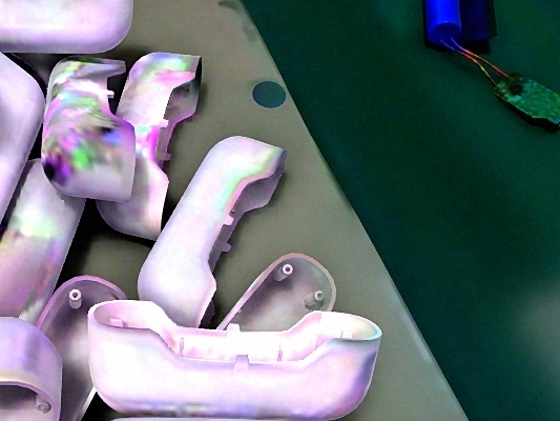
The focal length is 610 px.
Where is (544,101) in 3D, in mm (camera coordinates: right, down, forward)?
(143, -59, 329)

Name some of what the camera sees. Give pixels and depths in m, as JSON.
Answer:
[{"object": "blue battery", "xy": [443, 21], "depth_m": 0.334}, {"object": "pink shell", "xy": [198, 234], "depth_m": 0.234}]

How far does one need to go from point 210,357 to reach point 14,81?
4.93 inches

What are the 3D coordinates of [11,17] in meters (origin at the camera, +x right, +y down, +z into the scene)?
(-0.107, -0.077, 0.243)

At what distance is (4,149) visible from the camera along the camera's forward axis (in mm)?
217

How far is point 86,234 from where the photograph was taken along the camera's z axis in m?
0.259

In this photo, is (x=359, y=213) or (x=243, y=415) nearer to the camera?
(x=243, y=415)

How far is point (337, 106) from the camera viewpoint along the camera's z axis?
0.322 metres

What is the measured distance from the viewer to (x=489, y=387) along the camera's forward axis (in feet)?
0.849

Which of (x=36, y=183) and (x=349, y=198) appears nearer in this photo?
(x=36, y=183)

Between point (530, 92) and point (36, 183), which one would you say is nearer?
point (36, 183)

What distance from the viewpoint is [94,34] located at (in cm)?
24.9

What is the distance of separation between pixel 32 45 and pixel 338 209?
14.8cm

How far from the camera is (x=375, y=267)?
267mm

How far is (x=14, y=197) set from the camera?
0.738 feet

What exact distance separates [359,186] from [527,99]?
0.368 feet

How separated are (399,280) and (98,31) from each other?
0.169 meters

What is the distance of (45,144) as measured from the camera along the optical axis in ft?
0.702
